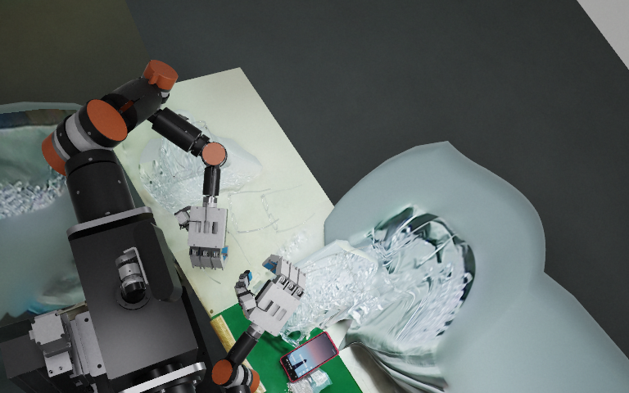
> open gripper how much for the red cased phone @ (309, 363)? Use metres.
0.08m.
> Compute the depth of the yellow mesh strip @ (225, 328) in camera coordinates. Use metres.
1.82m.
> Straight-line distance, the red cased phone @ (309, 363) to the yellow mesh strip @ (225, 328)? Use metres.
0.27m.
